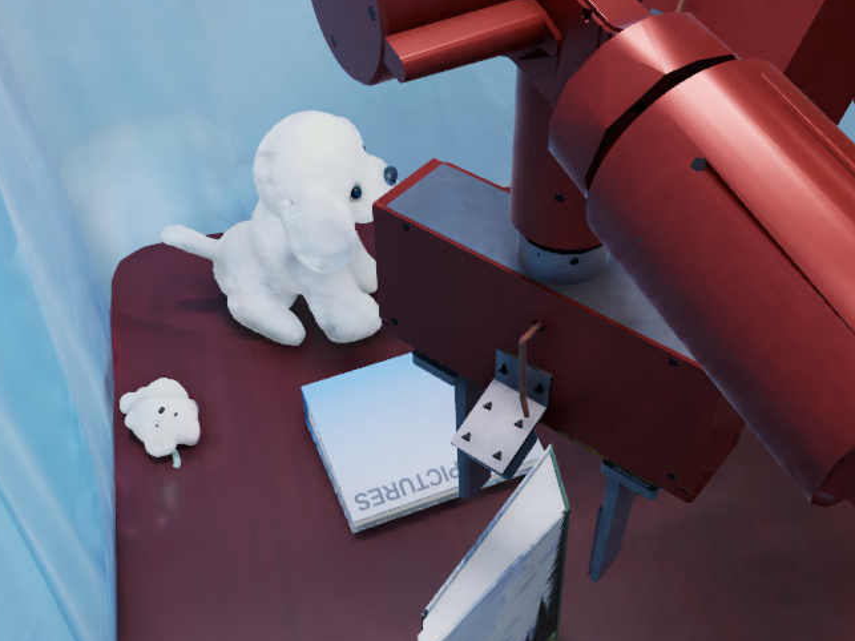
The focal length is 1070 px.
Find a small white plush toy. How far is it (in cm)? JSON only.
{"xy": [161, 418], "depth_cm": 84.4}
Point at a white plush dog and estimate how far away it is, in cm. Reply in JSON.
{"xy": [295, 256], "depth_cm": 84.8}
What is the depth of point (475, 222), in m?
0.437
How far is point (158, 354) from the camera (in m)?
0.932
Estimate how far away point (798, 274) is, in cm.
22.0
